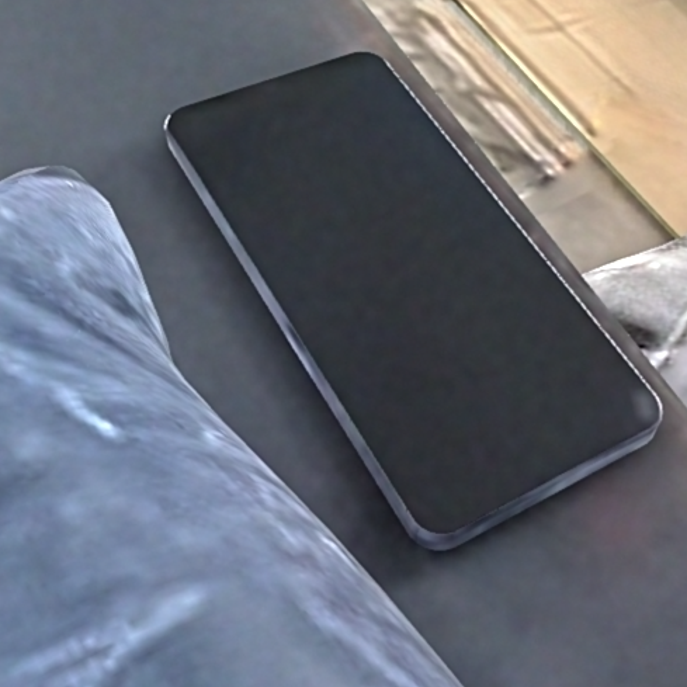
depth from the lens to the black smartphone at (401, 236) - 275 millimetres
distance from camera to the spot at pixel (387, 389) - 246 millimetres
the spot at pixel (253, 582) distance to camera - 146 millimetres
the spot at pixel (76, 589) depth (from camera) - 138 millimetres
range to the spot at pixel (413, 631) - 169 millimetres
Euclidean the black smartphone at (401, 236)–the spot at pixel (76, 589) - 160 millimetres
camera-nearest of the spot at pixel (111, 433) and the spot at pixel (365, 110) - The spot at pixel (111, 433)
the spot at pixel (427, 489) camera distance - 230 millimetres
